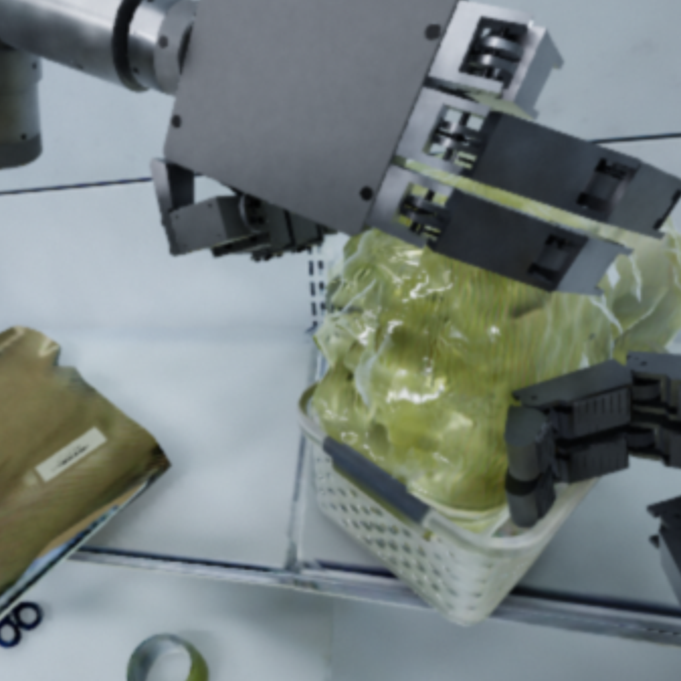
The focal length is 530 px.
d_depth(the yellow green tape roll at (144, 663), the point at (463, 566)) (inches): 15.0
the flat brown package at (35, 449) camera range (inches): 16.2
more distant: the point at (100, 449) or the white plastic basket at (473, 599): point at (100, 449)
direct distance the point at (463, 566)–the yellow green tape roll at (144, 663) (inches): 23.4
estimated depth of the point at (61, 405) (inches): 17.8
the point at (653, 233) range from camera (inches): 10.4
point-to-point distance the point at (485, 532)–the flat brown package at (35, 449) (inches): 13.7
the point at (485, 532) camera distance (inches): 13.2
